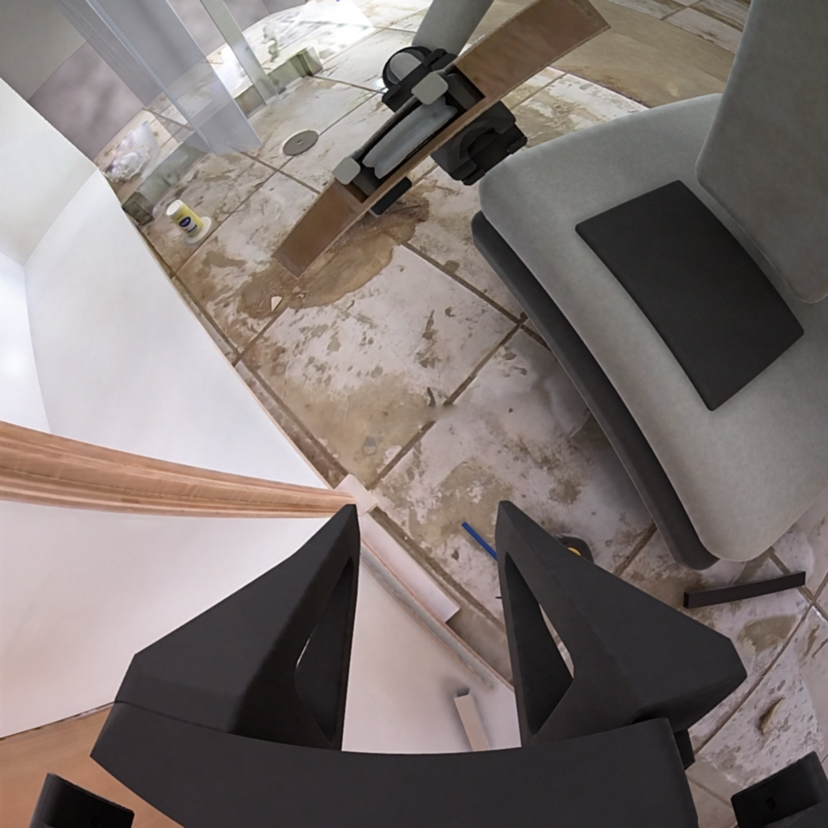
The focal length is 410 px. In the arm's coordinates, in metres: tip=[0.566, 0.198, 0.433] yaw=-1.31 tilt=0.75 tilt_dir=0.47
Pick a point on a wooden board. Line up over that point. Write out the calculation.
Wooden board: pixel (465, 88)
Going straight down, the gripper lands at: (483, 514)
Offset right in the image ≈ 0.022 m, ignoring height (the point only appears left of the landing spot because of the viewpoint)
Offset up in the image ≈ 0.103 m
Image right, in the arm's axes = (cos(yaw), sin(yaw)) = (cos(-1.31), sin(-1.31)) = (0.258, -0.966)
Image up, in the arm's axes = (-sin(yaw), cos(yaw)) = (0.966, 0.258)
Move = offset right × image right + offset up × image up = 0.022 × (0.258, -0.966) + 0.103 × (0.966, 0.258) = (0.105, 0.005) m
Target = tip + move = (0.566, 0.198) + (0.105, 0.005) = (0.671, 0.203) m
Distance to move = √(0.105² + 0.005²) = 0.105 m
Lined up already (within 0.02 m)? 0.105 ≥ 0.02, so no
